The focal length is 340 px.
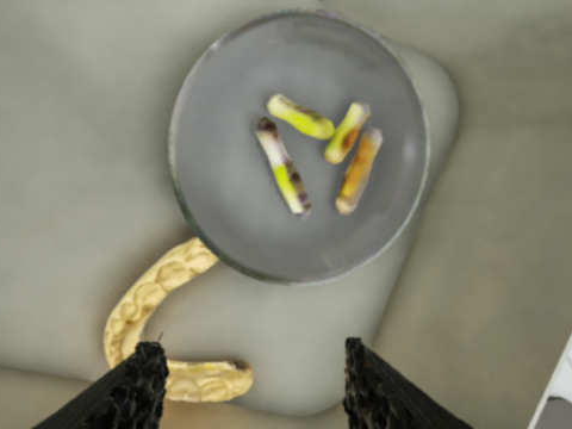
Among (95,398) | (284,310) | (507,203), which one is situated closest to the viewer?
(95,398)

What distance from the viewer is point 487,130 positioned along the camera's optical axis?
0.477 feet

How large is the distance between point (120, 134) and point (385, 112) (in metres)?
0.102

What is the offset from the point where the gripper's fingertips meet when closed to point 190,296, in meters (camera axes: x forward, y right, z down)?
(0.050, -0.032, -0.005)

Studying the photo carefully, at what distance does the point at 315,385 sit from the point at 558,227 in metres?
0.120

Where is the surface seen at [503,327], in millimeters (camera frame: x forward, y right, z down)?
(114, 69, 36)

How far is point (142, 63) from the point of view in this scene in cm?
12.4

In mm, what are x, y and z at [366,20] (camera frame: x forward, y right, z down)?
(140, 32, -78)

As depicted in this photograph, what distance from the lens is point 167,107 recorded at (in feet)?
0.423

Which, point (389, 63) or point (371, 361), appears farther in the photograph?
point (389, 63)

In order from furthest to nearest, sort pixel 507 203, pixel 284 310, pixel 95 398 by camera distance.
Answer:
1. pixel 284 310
2. pixel 507 203
3. pixel 95 398

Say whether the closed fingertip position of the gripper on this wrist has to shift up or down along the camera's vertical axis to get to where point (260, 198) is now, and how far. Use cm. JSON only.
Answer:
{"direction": "up", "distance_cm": 4.6}

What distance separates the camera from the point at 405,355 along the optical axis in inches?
5.83

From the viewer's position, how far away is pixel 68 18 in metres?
0.116

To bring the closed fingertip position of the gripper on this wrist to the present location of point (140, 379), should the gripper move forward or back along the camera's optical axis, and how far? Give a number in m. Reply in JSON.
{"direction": "back", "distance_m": 0.021}

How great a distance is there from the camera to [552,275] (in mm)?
106

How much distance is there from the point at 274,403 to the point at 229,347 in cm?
3.8

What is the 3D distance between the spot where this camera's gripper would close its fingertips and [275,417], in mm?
87

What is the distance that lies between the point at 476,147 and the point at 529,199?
0.122 feet

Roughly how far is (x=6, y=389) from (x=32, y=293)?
0.112 ft

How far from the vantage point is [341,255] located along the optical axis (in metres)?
0.137

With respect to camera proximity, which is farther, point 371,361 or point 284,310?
point 284,310

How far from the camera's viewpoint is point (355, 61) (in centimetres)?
12.9

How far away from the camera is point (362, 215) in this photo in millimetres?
146

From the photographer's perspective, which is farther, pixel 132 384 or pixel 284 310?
pixel 284 310

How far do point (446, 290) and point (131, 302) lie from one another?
122 mm

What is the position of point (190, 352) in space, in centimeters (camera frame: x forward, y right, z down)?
(14.8, -4.2, 6.0)
